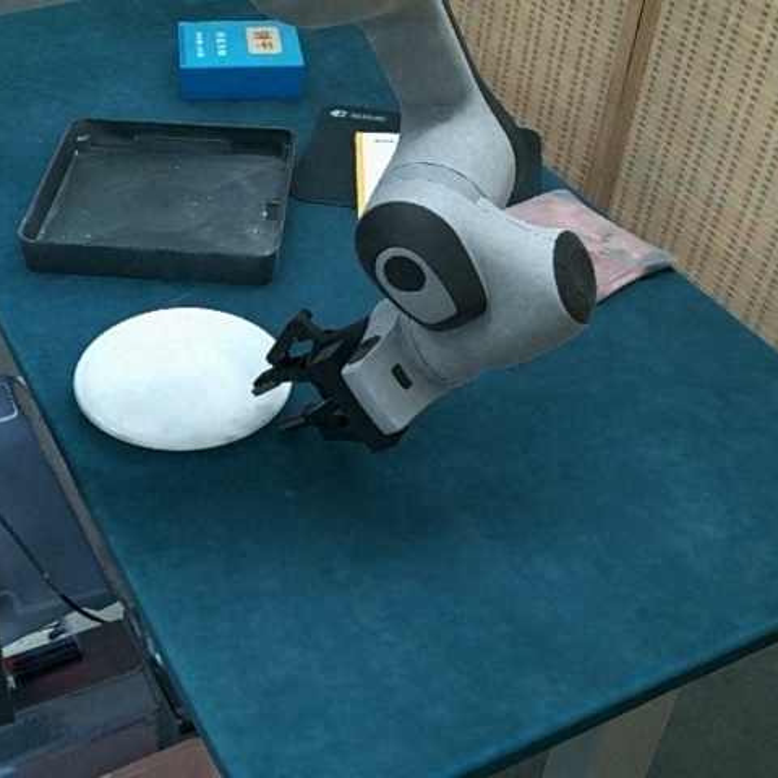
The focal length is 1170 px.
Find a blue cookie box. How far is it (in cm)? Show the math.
Pixel: (269, 47)
Edge pixels: (180, 60), (303, 60)
Span in pixels = 303 - 180 = 123 px
Actual span ≈ 16.4 cm
Depth = focal length × actual span / span in pixels = 1170 × 16.4 / 123 = 156.0 cm
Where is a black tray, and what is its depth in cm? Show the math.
Pixel: (172, 229)
Edge pixels: (35, 193), (285, 207)
Span in pixels = √((285 - 35)² + (207 - 193)²) = 250 px
Actual span ≈ 28.4 cm
Depth = focal length × actual span / span in pixels = 1170 × 28.4 / 250 = 132.9 cm
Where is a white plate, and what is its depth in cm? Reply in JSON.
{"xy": [198, 362], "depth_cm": 116.5}
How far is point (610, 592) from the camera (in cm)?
95.9
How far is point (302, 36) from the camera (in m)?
1.752
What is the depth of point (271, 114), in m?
1.564
